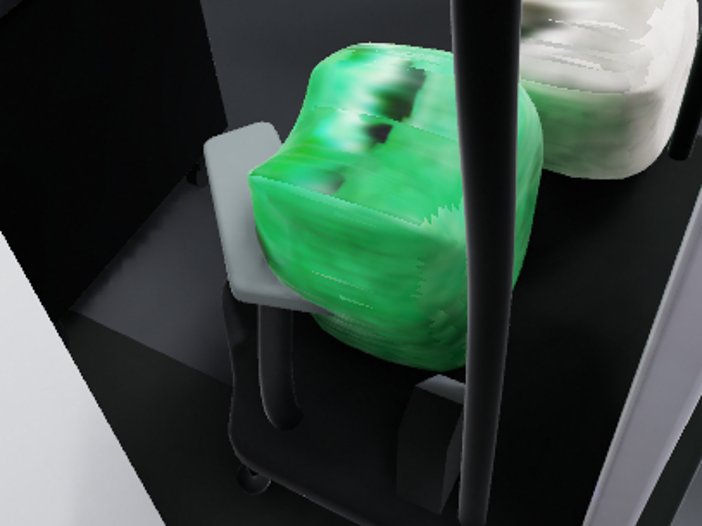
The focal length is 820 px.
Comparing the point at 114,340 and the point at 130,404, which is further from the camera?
the point at 114,340

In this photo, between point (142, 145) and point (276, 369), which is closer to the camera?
point (276, 369)

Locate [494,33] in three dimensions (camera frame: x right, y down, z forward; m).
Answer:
(0.058, -0.093, 0.338)

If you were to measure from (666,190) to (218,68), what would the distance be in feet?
4.487

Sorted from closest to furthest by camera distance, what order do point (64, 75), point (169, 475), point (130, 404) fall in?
1. point (64, 75)
2. point (169, 475)
3. point (130, 404)

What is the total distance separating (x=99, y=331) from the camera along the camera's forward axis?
1.627 m

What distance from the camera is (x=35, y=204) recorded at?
131.6 centimetres

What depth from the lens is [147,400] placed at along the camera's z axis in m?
1.516

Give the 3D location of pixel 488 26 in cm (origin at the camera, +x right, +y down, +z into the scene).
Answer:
(5.5, -9.5, 33.4)

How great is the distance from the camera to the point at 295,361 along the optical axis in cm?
100.4

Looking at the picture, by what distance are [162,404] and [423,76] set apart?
0.967 metres

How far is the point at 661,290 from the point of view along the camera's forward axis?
41.03 inches

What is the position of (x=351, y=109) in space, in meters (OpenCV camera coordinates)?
(0.000, -0.144, 0.770)

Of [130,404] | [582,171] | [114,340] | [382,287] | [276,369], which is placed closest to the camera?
[382,287]

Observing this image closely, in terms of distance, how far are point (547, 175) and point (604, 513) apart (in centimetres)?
68.3

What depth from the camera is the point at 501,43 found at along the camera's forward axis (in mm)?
344

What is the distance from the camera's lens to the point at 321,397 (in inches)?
38.14

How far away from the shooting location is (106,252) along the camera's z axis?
153.2 centimetres

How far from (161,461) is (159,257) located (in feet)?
1.605

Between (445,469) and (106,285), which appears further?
(106,285)

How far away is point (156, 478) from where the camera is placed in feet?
4.635

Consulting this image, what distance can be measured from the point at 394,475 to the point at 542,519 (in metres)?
0.156

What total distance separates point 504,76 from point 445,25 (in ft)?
6.453
